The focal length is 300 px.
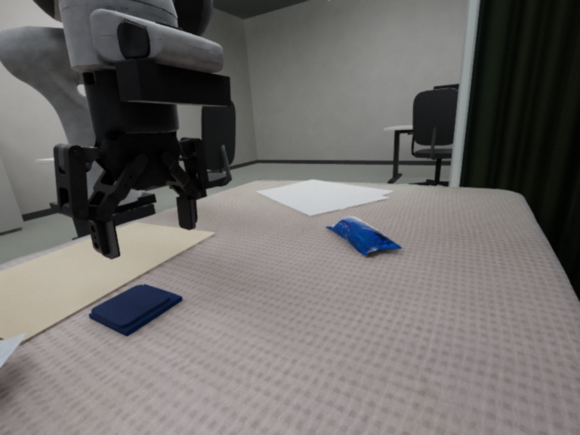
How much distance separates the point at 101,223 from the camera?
26.3cm

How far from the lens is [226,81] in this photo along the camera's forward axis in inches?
10.45

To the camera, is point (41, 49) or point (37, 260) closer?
point (37, 260)

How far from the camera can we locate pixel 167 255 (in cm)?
44.5

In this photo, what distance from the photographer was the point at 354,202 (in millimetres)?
656

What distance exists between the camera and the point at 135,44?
0.689 feet

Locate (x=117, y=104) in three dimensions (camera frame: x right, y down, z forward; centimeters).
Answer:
(-14.1, -9.2, 24.2)

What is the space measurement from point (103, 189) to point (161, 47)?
0.137 metres

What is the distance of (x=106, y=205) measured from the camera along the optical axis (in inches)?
10.21

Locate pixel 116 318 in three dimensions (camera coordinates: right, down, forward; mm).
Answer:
(-169, 98, 290)

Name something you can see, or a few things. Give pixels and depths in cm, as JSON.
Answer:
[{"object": "dark blue block", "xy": [143, 306], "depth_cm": 30.6}, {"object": "white paper sheets", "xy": [319, 194], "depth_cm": 75.1}, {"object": "blue snack packet", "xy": [357, 230], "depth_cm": 43.9}]

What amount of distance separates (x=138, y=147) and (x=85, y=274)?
23.4 centimetres

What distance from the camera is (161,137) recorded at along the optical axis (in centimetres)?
29.4

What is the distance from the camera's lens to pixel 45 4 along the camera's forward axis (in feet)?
0.898

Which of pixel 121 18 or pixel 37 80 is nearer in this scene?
pixel 121 18

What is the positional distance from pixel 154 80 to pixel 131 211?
2.016 ft

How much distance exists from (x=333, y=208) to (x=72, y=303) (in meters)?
0.462

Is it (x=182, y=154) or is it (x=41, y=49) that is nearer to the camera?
(x=182, y=154)
